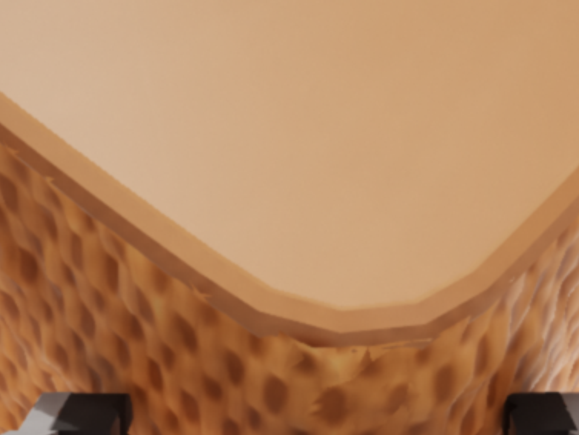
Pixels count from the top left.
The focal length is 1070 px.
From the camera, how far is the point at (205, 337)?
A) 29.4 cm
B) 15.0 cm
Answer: B
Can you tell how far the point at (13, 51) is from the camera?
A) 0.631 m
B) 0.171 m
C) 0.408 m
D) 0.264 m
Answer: B
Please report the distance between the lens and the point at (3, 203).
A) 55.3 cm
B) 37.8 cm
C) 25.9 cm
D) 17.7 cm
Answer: D
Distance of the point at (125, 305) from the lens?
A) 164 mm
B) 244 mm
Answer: A
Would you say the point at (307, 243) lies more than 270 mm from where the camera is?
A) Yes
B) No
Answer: B
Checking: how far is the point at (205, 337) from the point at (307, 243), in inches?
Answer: 0.8 in
